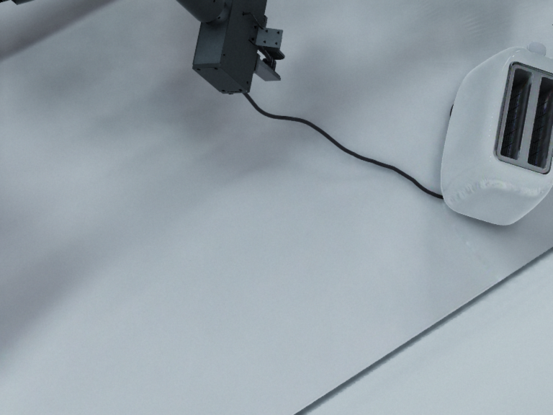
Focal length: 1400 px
(1) How much distance separates the camera from the spot at (383, 23)? Measure in m.
Solution: approx. 2.16 metres
(2) From where this photo was taken, how far away is the white toaster at (506, 147)? Measure in m.
Solution: approx. 2.04 metres
(3) The black power cord at (297, 119) is how far from the camera? Measure in m.
Solution: approx. 2.03 metres
(4) Say whether the spot at (541, 269) is located less than 4 metres from the camera that shot this.
Solution: yes
(5) Quick one: depth of the spot at (474, 307)? Measure in m.
Solution: approx. 2.01 metres
(6) please estimate depth for the spot at (221, 164)
Measure in m.
Solution: approx. 2.03 metres
